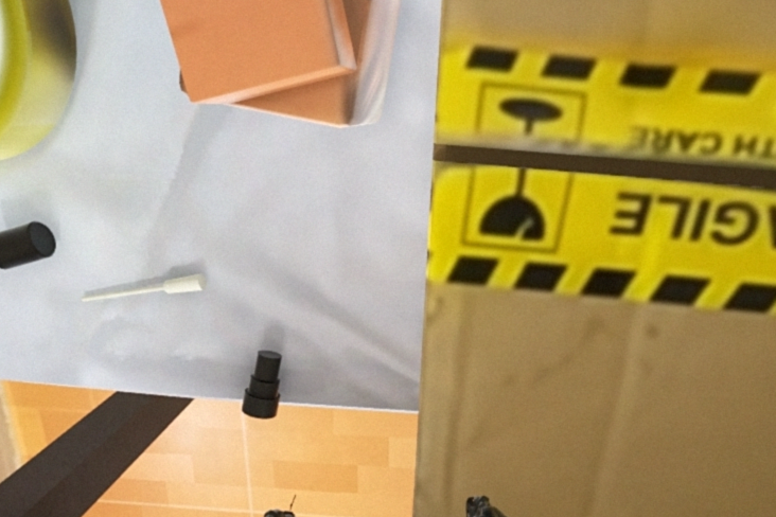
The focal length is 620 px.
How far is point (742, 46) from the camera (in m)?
0.135
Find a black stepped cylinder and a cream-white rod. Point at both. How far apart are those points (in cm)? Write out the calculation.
Black stepped cylinder: at (266, 375), depth ≈ 30.2 cm
Cream-white rod: at (176, 283), depth ≈ 29.8 cm
Gap across the image ≈ 6.2 cm
Depth gap = 30.2 − 29.8 = 0.4 cm
Distance = √(gap across the image² + depth gap²) = √(6.2² + 0.4²) = 6.2 cm
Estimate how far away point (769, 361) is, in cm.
15.9
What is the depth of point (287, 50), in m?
0.166
